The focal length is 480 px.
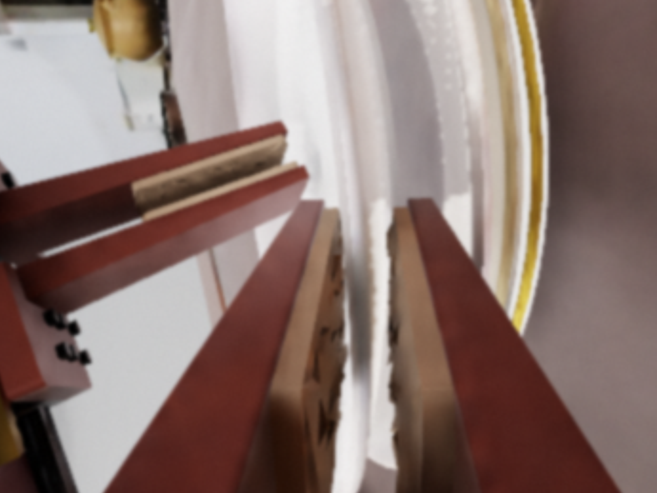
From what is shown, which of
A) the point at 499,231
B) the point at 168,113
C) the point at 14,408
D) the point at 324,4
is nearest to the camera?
the point at 324,4

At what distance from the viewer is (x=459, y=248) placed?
1.90 inches

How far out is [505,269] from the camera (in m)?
0.076

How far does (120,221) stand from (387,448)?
0.090 meters

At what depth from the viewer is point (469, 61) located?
0.202ft

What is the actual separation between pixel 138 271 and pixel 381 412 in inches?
2.91

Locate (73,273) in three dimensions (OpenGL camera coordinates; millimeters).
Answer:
(-53, -5, -103)

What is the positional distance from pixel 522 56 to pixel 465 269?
0.048 m

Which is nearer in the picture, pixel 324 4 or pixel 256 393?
pixel 256 393

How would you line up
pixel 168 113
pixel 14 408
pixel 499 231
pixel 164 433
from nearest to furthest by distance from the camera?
pixel 164 433
pixel 499 231
pixel 14 408
pixel 168 113

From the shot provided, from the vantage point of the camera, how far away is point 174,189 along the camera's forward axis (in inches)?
4.70

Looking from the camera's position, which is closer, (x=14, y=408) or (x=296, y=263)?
(x=296, y=263)

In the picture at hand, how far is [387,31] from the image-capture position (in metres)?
0.109

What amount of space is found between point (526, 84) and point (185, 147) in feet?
0.255

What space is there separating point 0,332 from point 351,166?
77 millimetres

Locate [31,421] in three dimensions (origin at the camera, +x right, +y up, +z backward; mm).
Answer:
(-66, -39, -111)

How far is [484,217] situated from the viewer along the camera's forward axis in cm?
6.5

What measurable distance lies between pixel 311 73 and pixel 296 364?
0.340ft

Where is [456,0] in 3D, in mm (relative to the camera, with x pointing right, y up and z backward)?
(17, 32, -61)

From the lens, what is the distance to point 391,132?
8.6 cm

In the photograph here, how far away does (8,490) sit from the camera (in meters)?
0.095

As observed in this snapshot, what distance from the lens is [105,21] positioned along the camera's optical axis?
129.4cm
